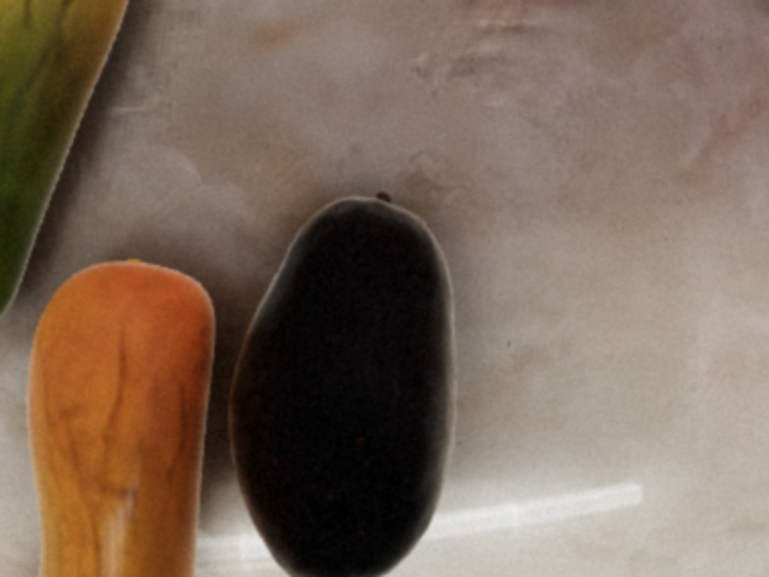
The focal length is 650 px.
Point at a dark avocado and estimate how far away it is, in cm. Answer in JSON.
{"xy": [337, 512], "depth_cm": 12.5}
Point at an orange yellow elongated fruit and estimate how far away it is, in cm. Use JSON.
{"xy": [149, 398], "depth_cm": 12.9}
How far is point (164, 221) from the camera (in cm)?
16.4
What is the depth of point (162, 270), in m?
0.139
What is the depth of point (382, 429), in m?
0.121
